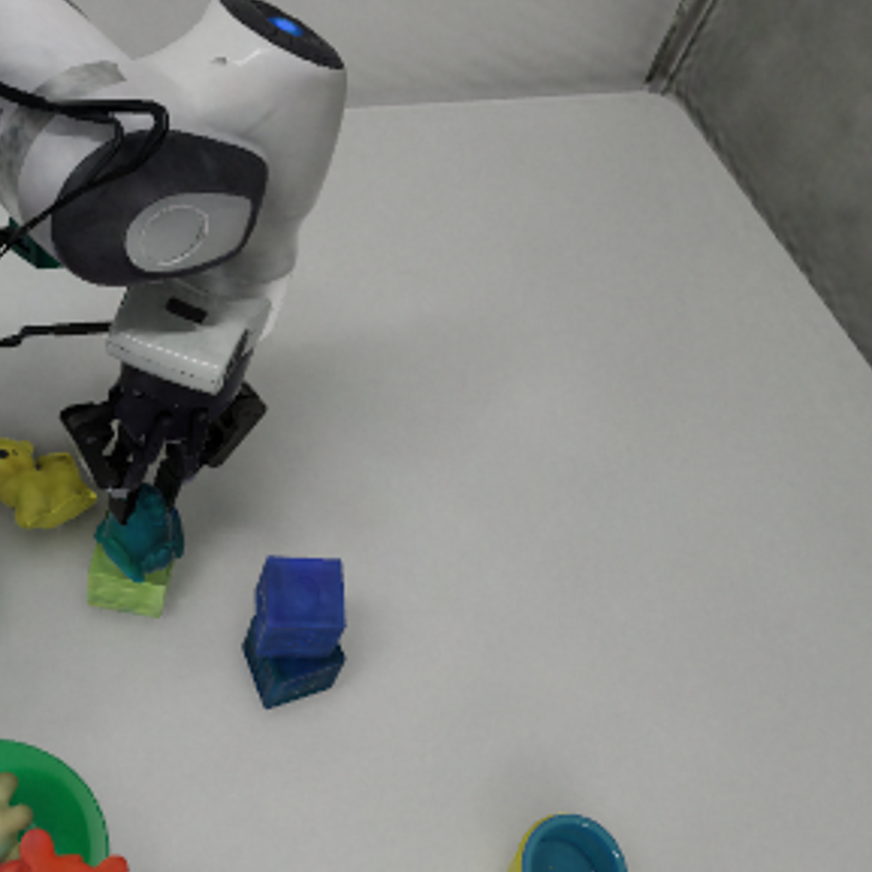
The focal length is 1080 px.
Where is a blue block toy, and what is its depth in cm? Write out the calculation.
Location: (294, 629)
Edge pixels: (300, 558), (300, 657)
Apparent size = 657 - 558 = 99 px
Actual size: about 7.2 cm
Distance = focal length * actual size / apparent size = 1080 * 7.2 / 99 = 78.5 cm
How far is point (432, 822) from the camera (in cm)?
79.9
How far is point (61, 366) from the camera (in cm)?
90.8
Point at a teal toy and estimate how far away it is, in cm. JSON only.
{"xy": [161, 547], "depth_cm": 75.7}
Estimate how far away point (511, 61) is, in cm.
127.2
